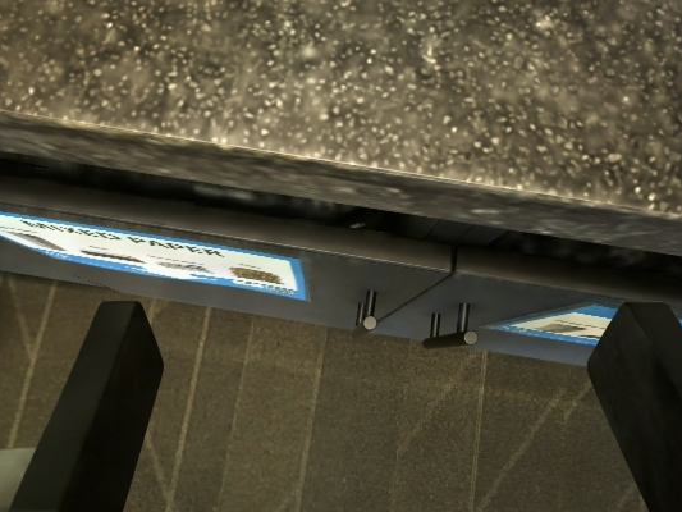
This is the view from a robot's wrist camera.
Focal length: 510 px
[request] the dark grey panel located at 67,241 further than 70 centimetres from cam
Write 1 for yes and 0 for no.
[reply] 0
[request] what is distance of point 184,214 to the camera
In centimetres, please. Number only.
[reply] 32.6
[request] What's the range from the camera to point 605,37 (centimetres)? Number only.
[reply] 15.9
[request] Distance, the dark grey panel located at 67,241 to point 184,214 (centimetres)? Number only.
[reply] 16.4
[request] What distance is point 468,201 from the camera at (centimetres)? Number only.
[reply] 16.0
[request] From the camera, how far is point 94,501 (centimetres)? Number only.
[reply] 7.2
